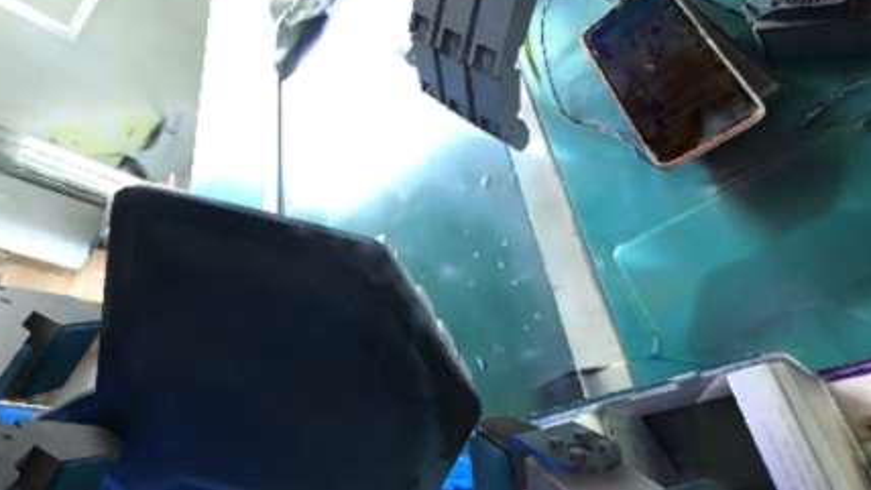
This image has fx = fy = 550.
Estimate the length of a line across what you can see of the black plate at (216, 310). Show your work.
True size: about 12.4 cm
Edges: (103, 293), (445, 482)
Apparent size = sqrt((445 - 103)^2 + (482 - 293)^2) = 391 px
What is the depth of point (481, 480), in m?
0.16
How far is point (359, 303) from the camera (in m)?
0.15
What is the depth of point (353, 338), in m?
0.15
